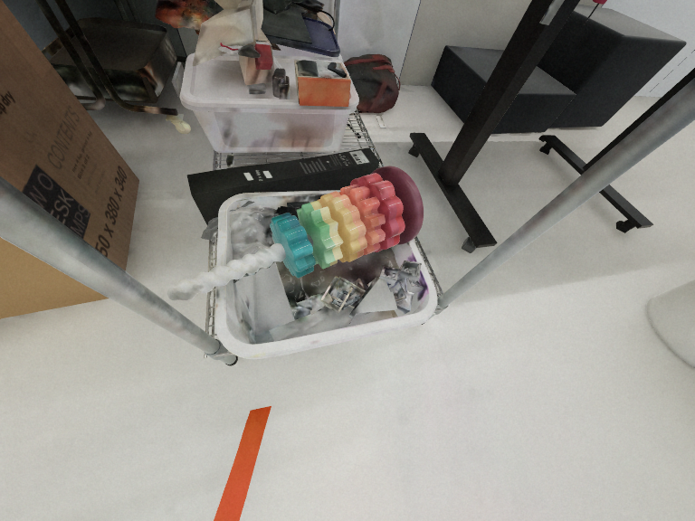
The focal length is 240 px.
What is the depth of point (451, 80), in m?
1.359
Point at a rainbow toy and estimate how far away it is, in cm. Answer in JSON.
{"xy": [273, 253], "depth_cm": 35.6}
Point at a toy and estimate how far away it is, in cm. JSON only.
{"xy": [322, 219], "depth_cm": 36.5}
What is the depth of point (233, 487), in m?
0.455
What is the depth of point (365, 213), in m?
0.389
